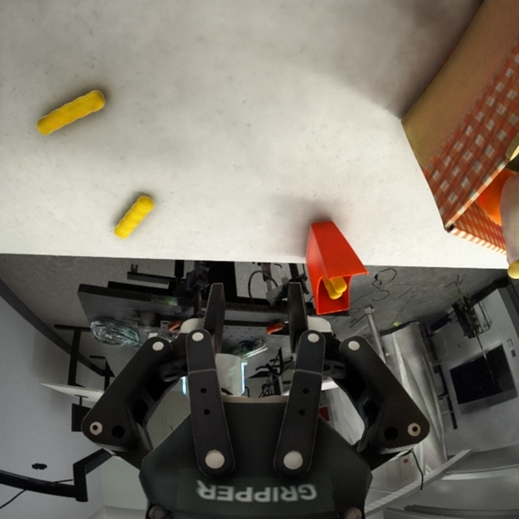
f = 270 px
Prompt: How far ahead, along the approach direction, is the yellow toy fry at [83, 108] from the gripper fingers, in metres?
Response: 0.027

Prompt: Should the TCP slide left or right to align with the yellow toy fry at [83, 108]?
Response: left

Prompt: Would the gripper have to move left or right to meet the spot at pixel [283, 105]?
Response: right

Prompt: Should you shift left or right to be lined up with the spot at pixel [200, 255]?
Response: left

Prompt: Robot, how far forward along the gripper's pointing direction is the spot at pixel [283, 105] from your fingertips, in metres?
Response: 0.060

